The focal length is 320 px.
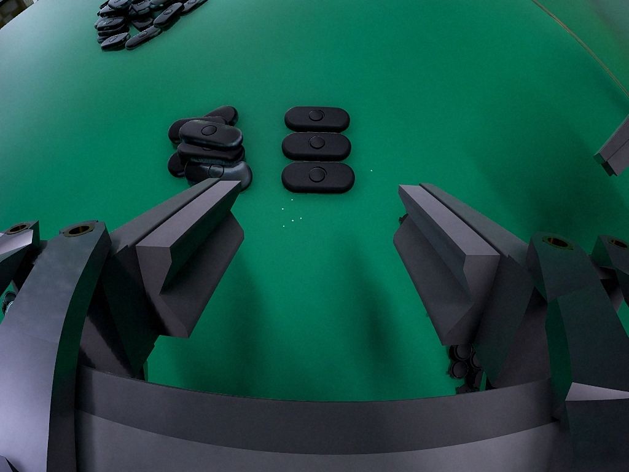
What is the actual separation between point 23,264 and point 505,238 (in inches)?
3.70

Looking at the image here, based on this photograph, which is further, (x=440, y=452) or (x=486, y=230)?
(x=486, y=230)

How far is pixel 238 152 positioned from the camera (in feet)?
0.613

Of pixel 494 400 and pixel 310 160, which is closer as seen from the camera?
pixel 494 400

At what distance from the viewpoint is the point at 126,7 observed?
25.0 centimetres

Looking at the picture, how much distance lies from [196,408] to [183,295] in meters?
0.047

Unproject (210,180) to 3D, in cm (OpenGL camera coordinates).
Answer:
(-3.5, 1.8, -10.1)

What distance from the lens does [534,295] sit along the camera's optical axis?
0.041 meters

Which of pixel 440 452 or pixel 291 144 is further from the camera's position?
pixel 291 144

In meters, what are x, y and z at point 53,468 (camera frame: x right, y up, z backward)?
(-0.016, -0.014, -0.011)

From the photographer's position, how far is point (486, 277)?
0.177 feet

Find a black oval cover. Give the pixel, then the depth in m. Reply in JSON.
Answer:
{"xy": [299, 172], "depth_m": 0.192}

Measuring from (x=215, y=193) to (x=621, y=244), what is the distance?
10.2cm

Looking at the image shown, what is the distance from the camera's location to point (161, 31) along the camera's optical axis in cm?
26.0

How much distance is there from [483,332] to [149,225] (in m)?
0.072

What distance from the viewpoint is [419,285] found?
0.079 meters

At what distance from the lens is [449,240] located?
0.198 ft

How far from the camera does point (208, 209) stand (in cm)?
7.4
